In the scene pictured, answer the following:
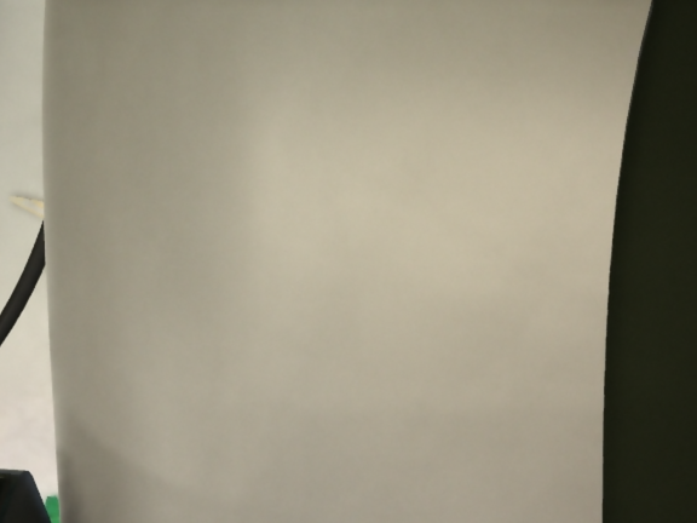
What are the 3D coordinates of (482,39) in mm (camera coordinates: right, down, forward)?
(12, -20, 93)

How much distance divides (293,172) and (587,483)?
0.131ft

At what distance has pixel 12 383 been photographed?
1.11 m

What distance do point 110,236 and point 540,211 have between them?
4.2cm

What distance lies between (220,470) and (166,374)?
11 millimetres

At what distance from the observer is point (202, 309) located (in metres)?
0.10

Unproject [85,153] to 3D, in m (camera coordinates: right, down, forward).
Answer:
(-0.027, -0.011, 0.105)

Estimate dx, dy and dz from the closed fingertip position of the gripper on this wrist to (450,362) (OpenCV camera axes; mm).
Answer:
(-1, -11, -26)

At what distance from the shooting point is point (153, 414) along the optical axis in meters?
0.10

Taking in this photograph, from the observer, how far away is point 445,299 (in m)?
0.10

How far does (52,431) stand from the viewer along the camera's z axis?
1.11 metres

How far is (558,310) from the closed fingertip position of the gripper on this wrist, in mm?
33

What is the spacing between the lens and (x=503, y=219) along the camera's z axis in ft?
0.31

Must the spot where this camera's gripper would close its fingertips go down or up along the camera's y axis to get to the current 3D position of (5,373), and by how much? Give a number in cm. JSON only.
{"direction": "down", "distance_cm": 9.8}

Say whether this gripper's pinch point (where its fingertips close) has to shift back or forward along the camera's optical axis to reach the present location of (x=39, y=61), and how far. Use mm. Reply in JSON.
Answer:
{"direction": "forward", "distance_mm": 928}

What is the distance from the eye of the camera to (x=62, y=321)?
4.37 inches

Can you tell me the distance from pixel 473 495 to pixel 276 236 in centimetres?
3.1

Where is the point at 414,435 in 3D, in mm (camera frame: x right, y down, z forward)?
(6, 16, 97)

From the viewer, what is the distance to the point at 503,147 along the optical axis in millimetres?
93

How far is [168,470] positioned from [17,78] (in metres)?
1.02

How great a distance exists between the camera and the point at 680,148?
9.2 centimetres
